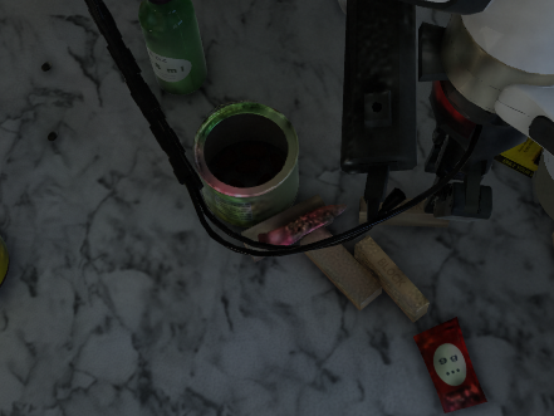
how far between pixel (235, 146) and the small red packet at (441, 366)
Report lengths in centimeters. Approximately 26.6 cm.
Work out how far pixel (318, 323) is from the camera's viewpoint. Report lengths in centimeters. Approximately 75.9 cm.
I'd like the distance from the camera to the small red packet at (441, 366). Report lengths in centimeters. Approximately 73.0 cm.
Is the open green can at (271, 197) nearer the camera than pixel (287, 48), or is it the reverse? The open green can at (271, 197).
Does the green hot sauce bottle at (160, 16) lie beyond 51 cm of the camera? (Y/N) Y.
